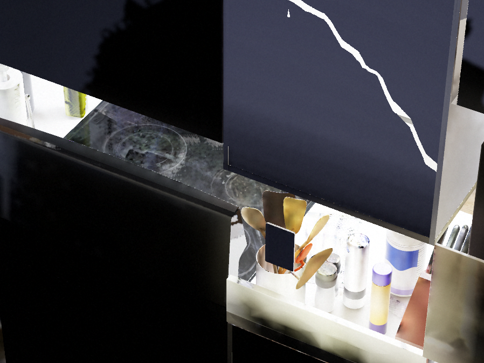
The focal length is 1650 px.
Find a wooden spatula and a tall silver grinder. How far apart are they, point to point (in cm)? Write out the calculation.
Wooden spatula: pixel (294, 223), depth ≈ 410.3 cm
Tall silver grinder: pixel (358, 268), depth ≈ 409.8 cm
Difference across the image ≈ 19.7 cm
Depth difference = 410.3 − 409.8 = 0.5 cm
Distance = √(difference across the image² + depth difference²) = √(19.7² + 0.5²) = 19.7 cm
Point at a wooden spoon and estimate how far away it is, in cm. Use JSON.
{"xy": [255, 221], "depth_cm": 413.3}
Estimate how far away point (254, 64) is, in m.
3.630
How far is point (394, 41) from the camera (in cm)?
339.8
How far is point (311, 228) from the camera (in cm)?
441.6
